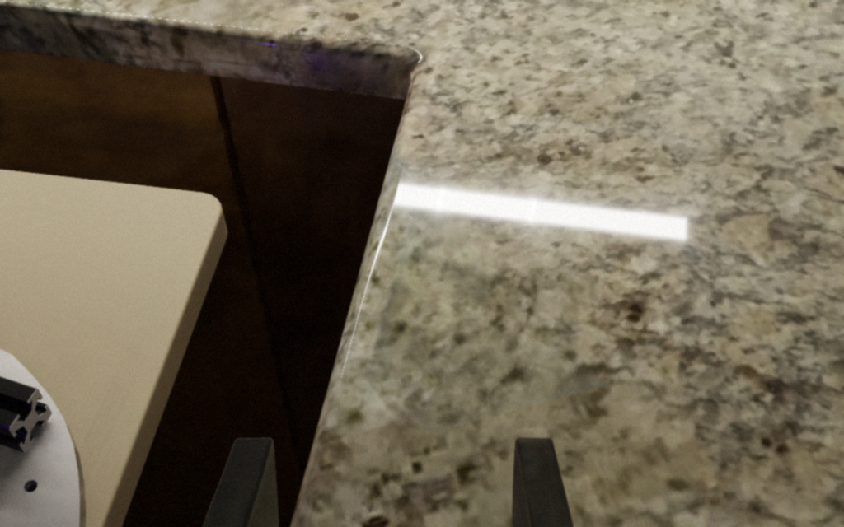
- Is the spot at (700, 100) inside 65 centimeters of the manipulator's finger tips?
- yes
- To center the gripper on the spot at (832, 511), go left or right?
- right
- What is the remaining forward travel for the fingers to reach the spot at (410, 243)?
- approx. 22.4 centimeters
- With a tolerance of 1.1 centimeters, is the gripper pointed at the spot at (410, 243)?
- no
- How far must the end effector move forward until its tips are level with the spot at (832, 511)?
- approx. 11.7 centimeters
